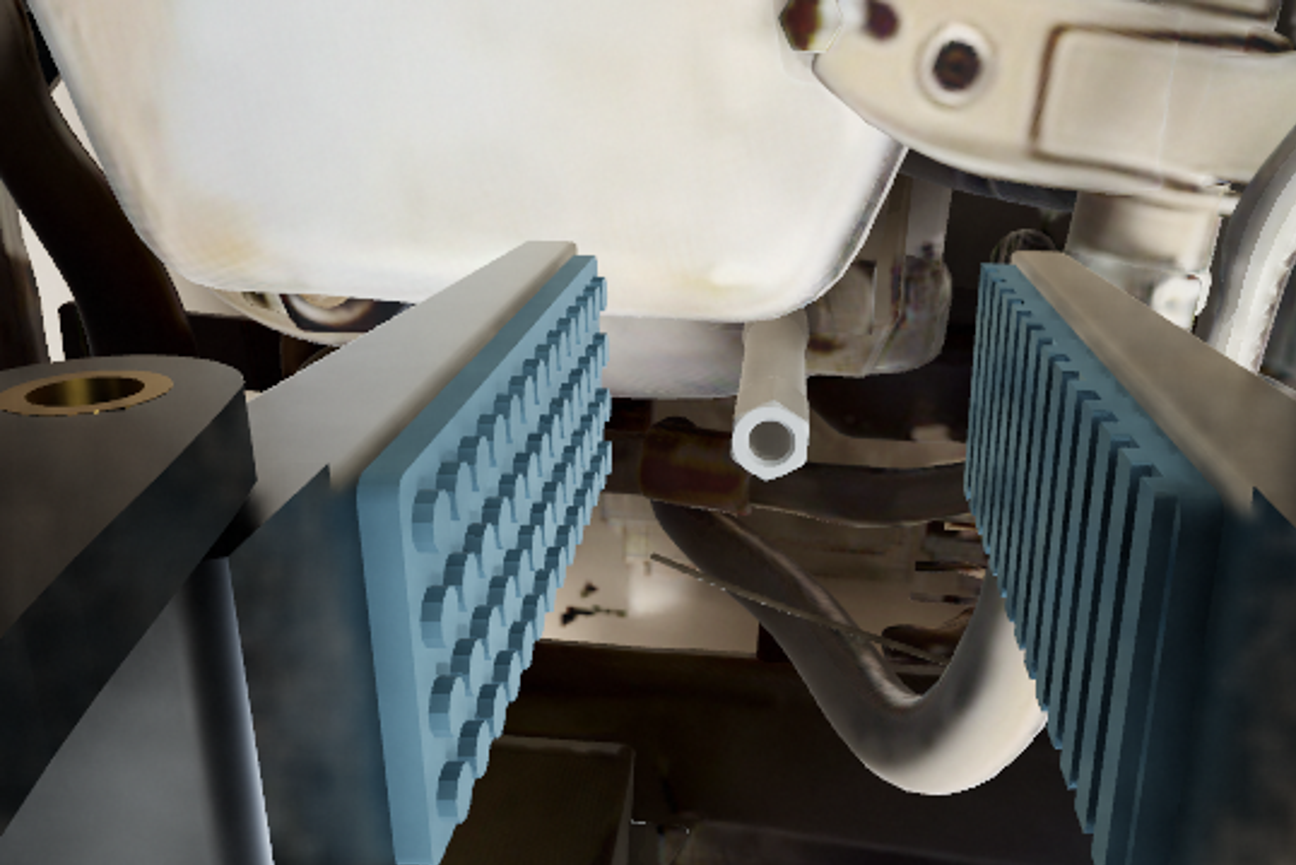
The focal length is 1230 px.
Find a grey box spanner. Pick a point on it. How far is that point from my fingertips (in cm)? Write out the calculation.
Where the fingertips would meet: at (791, 378), depth: about 11.4 cm
Grey box spanner: at (786, 413), depth: about 18.7 cm
Ahead = object depth - fingertip depth = 18.7 - 11.4 = 7.3 cm
Right of the fingertips: about 0.0 cm
Down from the fingertips: about -0.1 cm
Straight-line distance = sqrt(ahead^2 + right^2 + down^2) = sqrt(7.3^2 + 0.0^2 + (-0.1)^2) = 7.3 cm
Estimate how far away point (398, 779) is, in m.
0.062
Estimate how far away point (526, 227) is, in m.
0.189
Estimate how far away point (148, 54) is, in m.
0.182
